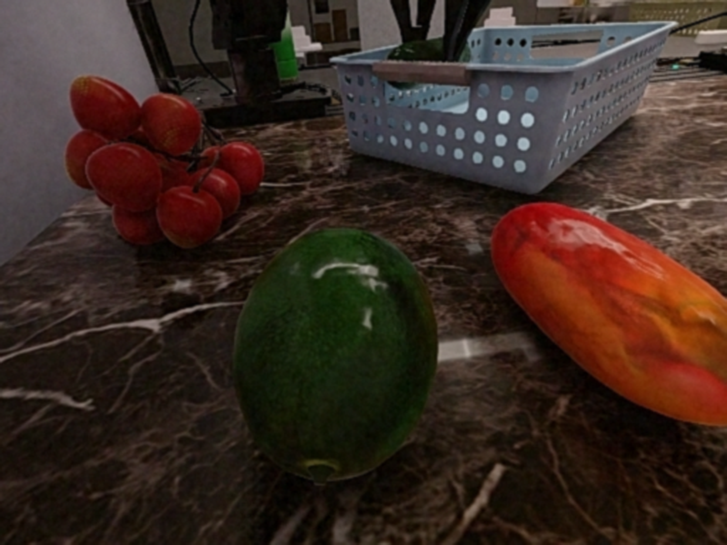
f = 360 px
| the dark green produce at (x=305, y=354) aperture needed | 55 mm |
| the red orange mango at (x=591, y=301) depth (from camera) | 120 mm |
